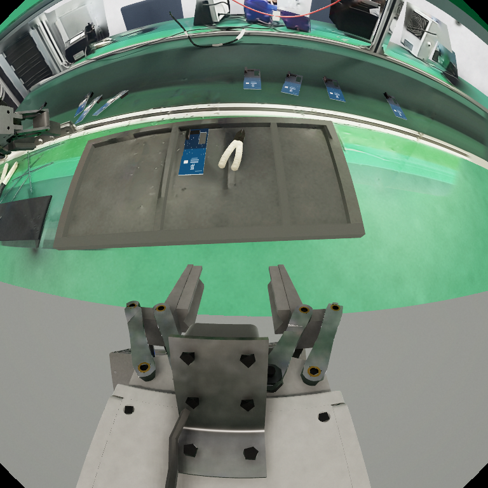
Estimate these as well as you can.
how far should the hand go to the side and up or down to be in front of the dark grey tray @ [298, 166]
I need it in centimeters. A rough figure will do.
Right 9 cm and up 8 cm.
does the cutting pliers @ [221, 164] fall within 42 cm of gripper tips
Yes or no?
Yes.
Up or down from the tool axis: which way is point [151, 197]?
Up.
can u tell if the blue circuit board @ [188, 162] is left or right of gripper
Left.
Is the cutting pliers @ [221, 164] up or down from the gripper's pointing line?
Up.
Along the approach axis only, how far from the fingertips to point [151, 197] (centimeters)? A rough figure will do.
~14 cm.
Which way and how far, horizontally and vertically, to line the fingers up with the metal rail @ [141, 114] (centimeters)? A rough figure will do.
Left 20 cm and up 19 cm.
